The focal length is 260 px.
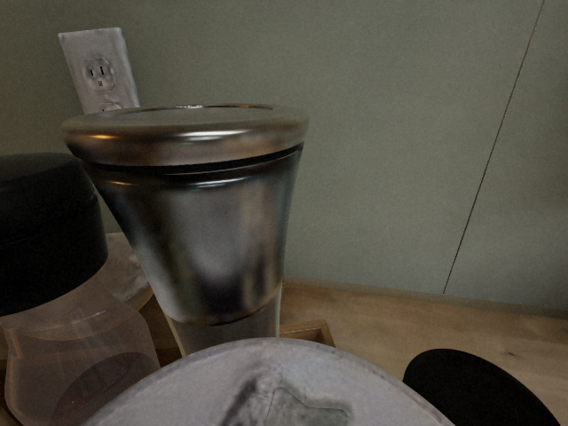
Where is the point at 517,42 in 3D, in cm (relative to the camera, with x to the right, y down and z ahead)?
(16.3, -11.9, 17.9)

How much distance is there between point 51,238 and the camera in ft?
0.266

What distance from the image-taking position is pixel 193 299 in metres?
0.074

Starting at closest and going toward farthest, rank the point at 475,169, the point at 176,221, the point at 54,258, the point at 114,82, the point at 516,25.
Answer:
the point at 176,221 → the point at 54,258 → the point at 516,25 → the point at 475,169 → the point at 114,82

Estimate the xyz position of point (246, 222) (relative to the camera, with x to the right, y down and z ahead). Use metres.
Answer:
(-0.009, 0.002, 0.064)

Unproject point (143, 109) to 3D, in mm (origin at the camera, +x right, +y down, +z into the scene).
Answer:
(-46, -34, 83)

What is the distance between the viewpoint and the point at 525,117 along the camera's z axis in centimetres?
19.7

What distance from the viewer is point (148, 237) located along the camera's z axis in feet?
0.207

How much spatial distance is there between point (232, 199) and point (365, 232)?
9.15 inches

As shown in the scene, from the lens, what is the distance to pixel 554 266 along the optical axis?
0.242m

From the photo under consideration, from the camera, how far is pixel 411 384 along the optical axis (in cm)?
9.7

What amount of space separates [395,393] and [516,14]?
0.249m

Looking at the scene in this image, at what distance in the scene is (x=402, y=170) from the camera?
9.18 inches

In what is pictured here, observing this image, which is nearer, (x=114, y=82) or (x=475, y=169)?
(x=475, y=169)

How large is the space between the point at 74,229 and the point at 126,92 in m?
0.220

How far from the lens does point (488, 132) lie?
0.206 metres

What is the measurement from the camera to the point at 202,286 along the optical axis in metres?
0.071

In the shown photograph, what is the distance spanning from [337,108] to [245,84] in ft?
0.278

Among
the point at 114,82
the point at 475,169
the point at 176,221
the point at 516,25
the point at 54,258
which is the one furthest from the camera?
the point at 114,82

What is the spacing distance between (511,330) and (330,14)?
31.6 cm

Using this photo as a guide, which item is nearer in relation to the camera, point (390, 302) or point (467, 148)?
point (467, 148)

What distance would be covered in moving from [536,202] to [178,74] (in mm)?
337

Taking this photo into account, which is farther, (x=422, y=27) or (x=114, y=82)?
(x=114, y=82)
